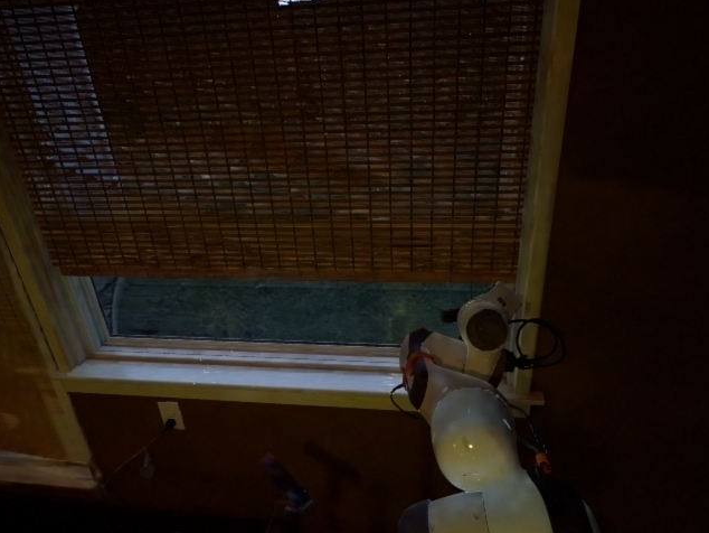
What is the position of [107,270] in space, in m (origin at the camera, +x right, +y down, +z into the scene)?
(-0.722, 0.011, 1.498)

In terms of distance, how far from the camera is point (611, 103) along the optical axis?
3.474 ft

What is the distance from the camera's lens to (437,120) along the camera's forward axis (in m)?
1.156

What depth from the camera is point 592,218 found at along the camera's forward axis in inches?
46.41

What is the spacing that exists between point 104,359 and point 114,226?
1.707 ft

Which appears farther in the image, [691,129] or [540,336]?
[540,336]

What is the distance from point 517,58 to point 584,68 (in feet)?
0.442

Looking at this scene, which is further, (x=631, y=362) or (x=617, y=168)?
(x=631, y=362)

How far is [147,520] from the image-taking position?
78.00 inches

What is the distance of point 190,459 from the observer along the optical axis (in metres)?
1.776

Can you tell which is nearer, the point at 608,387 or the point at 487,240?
the point at 487,240

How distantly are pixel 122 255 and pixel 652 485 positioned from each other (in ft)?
5.572

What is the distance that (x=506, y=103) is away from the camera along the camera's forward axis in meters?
1.119

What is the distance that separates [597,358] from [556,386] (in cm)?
13.7

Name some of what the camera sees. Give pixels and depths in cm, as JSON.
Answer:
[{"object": "brown woven window blinds", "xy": [328, 250], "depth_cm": 134.5}, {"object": "wall socket", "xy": [171, 412], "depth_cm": 166.7}]

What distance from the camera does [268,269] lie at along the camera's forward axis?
139.8 cm

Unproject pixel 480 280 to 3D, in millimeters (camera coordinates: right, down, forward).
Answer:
(329, 36, 1337)

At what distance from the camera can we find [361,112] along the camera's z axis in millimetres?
1174
